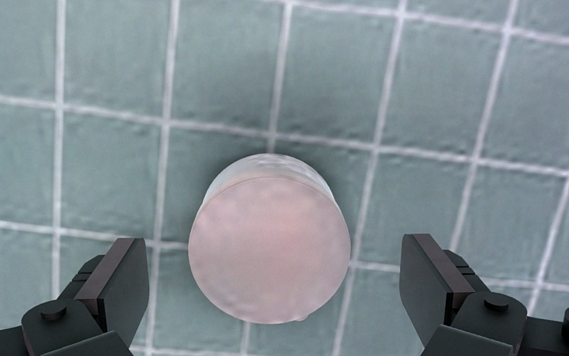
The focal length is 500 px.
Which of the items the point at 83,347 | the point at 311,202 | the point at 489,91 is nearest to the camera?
the point at 83,347

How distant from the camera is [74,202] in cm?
18.9

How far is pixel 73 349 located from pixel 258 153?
0.370 feet

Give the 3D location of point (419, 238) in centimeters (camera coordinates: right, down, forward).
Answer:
(3.8, 1.7, 14.2)

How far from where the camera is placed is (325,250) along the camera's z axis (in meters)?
0.163

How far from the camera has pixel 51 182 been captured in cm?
18.7

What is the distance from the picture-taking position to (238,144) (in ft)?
0.608

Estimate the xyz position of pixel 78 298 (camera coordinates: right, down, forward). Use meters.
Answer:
(-0.045, 0.026, 0.111)

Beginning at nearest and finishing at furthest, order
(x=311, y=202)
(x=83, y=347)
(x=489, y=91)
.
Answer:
(x=83, y=347), (x=311, y=202), (x=489, y=91)

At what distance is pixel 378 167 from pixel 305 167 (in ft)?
0.096

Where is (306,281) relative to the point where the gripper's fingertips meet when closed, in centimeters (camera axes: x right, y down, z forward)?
(1.0, 0.9, 1.3)

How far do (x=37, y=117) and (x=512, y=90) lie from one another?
171 millimetres

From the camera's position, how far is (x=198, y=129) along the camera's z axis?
18.3 cm

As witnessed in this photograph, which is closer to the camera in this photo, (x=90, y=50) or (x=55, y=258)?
(x=90, y=50)

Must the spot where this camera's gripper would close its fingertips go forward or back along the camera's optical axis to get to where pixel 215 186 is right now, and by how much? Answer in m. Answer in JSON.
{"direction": "forward", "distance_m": 0.019}

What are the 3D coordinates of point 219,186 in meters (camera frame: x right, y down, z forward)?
(-0.021, 0.003, 0.162)

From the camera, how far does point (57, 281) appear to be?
19.8 centimetres

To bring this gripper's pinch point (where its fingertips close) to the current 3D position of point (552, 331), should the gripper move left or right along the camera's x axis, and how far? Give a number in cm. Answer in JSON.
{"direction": "right", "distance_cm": 5.9}

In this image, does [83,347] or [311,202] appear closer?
[83,347]

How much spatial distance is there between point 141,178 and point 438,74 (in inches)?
4.52

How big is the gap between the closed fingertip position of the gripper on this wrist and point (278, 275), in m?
0.014

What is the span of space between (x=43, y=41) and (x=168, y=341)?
124 millimetres

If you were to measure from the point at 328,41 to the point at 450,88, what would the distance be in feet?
0.157

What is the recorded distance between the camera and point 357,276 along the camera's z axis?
0.202 meters

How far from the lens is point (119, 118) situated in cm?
18.1

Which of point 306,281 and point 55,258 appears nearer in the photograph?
point 306,281

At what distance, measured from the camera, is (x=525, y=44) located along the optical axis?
17.9 cm
